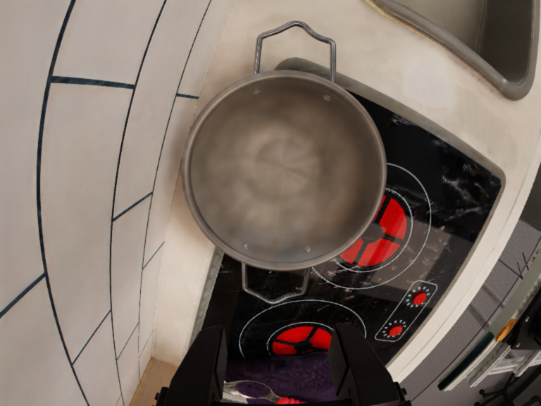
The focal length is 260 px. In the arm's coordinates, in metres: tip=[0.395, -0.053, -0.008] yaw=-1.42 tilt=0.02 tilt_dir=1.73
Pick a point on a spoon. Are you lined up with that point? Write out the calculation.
Spoon: pixel (275, 397)
Where the gripper would land: (279, 302)
Error right in the picture ≈ -0.002 m
Error up in the picture ≈ -0.124 m
Picture right, in the arm's axes = (cos(yaw), sin(yaw)) = (cos(-1.42), sin(-1.42)) = (0.150, -0.989)
Picture up, in the arm's axes = (-sin(yaw), cos(yaw)) = (0.989, 0.150)
Move = error right × picture right + error up × picture up = -0.002 × (0.150, -0.989) + (-0.124) × (0.989, 0.150) = (-0.123, -0.017) m
Goal = tip + move = (0.395, -0.053) + (-0.123, -0.017) = (0.272, -0.070) m
Length of the move = √((-0.123)² + (-0.017)²) = 0.124 m
Lined up (within 0.02 m)? 0.124 ≥ 0.02, so no
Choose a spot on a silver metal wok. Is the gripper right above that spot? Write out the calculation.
Silver metal wok: pixel (258, 170)
Where the gripper would land: (279, 302)
Error right in the picture ≈ -0.015 m
Error up in the picture ≈ 0.071 m
Picture right, in the arm's axes = (cos(yaw), sin(yaw)) = (cos(-1.42), sin(-1.42)) = (0.150, -0.989)
Picture up, in the arm's axes = (-sin(yaw), cos(yaw)) = (0.989, 0.150)
Move = error right × picture right + error up × picture up = -0.015 × (0.150, -0.989) + 0.071 × (0.989, 0.150) = (0.068, 0.025) m
Goal = tip + move = (0.395, -0.053) + (0.068, 0.025) = (0.463, -0.028) m
Length of the move = √(0.068² + 0.025²) = 0.072 m
Lined up (within 0.02 m)? 0.072 ≥ 0.02, so no
